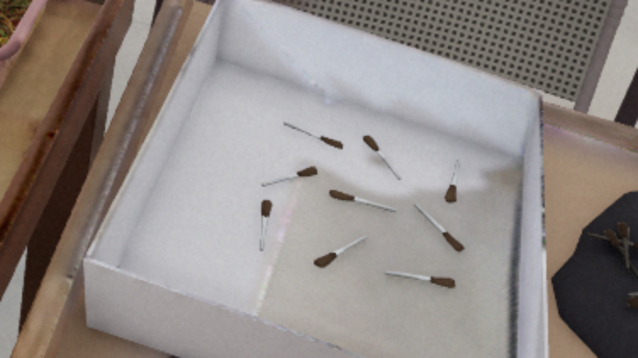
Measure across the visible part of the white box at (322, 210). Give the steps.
Real span ≈ 25.2 cm
Endpoints: (139, 149), (546, 285)
Span in pixels = sqrt((546 - 139)^2 + (285 - 149)^2) = 429 px
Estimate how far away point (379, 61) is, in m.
0.810
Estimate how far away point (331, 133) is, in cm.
80.3
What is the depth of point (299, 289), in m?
0.683
